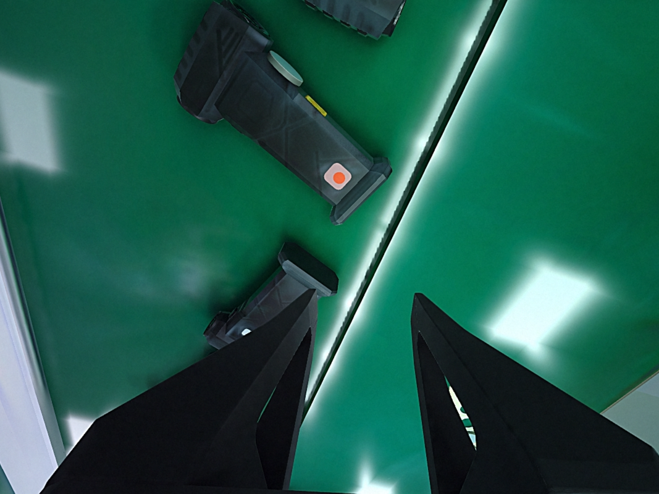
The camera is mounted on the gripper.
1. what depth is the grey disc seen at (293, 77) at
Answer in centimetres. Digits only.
20.3
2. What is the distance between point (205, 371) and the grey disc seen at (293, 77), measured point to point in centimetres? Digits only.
19.7
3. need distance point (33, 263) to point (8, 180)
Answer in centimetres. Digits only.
9.6
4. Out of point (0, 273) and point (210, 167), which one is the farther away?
point (0, 273)
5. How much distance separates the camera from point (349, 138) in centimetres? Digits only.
23.0
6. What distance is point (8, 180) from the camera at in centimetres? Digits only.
30.4
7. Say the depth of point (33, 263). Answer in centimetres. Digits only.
35.4
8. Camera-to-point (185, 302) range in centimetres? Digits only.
36.0
